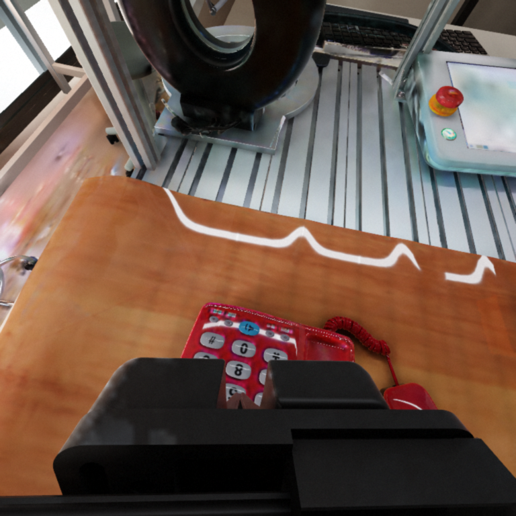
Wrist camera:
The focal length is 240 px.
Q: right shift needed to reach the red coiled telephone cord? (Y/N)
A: Y
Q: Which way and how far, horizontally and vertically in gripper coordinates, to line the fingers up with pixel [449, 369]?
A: Aligning the claw with pixel [449, 369] in gripper coordinates takes 22.8 cm to the right and 7.9 cm down.
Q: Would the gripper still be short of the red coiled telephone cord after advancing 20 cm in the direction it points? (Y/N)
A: N
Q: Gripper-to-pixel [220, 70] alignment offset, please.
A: Correction is 2.7 cm to the left and 25.2 cm up.
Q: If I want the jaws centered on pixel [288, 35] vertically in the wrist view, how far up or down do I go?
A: Just 27.1 cm up.
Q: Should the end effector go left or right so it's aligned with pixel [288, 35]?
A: Right, as far as I can tell.
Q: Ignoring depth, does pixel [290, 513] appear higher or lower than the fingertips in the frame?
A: Pixel [290, 513] is lower in the frame.
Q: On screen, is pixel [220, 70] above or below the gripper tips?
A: In the frame, pixel [220, 70] is above the gripper tips.
